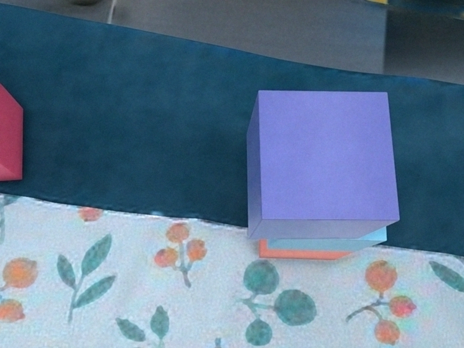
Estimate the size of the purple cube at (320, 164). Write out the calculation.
Physical size ≈ 8.6 cm
Opposite edges: (247, 165), (394, 163)
Size in pixels = √((394 − 247)² + (165 − 163)²) = 147 px
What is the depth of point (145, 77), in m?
0.494
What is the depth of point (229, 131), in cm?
48.4
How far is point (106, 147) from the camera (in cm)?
47.3
